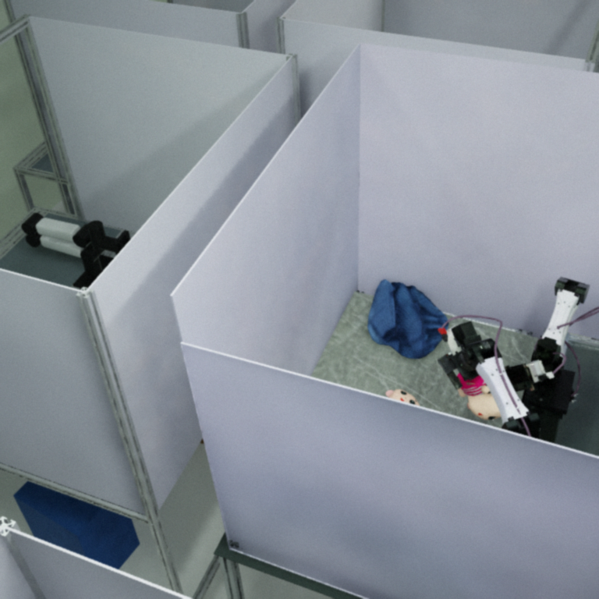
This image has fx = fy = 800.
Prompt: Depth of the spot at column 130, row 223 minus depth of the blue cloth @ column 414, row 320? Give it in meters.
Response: 0.51 m.

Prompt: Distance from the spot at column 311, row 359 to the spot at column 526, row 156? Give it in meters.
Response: 0.97 m.

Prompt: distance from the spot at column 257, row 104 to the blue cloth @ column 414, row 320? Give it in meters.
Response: 1.00 m.

